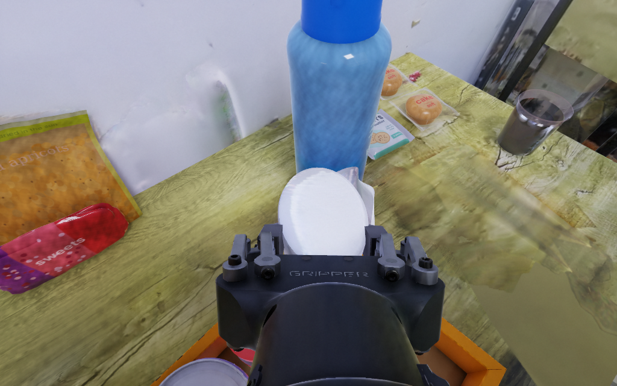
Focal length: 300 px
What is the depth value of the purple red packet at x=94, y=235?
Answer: 15.6 inches
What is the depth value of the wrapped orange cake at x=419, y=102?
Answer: 21.6 inches
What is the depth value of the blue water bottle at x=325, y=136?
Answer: 13.4 inches
